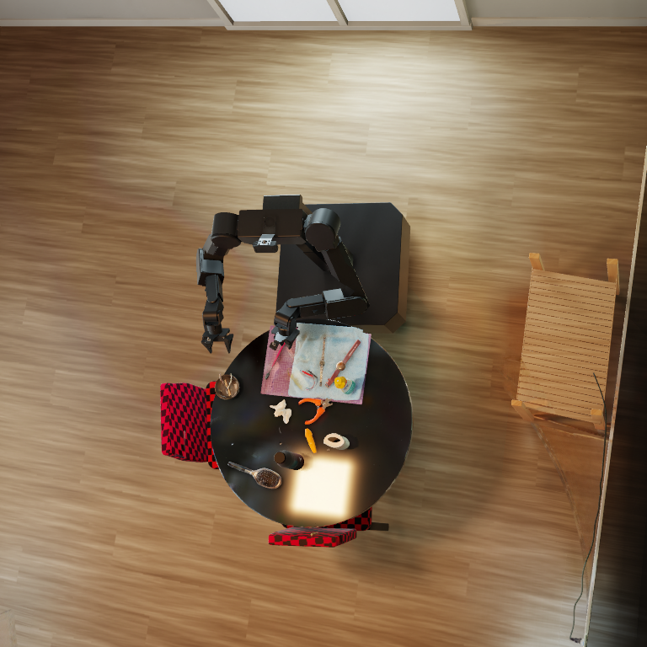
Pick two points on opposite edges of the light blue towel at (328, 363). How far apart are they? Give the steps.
Physical size ≈ 31.8 cm
Edges: (325, 399), (332, 325)
Apparent size = √((332 - 325)² + (399 - 325)²) = 74 px
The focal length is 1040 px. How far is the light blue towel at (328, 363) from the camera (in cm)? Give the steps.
Depth = focal length · physical size / apparent size = 1040 · 31.8 / 74 = 446.9 cm
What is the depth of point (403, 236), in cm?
503.5
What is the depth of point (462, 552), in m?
4.863
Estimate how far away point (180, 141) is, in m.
5.702
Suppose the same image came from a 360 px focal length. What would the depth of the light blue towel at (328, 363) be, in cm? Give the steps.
Depth = focal length · physical size / apparent size = 360 · 31.8 / 74 = 154.7 cm
